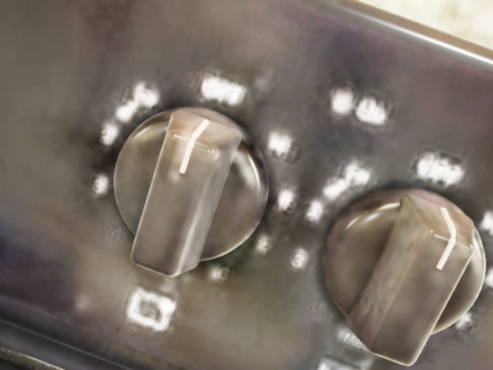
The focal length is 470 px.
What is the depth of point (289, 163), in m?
0.152
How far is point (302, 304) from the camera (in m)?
0.164
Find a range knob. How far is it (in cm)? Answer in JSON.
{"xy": [393, 238], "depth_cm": 13.8}
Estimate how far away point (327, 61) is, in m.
0.143
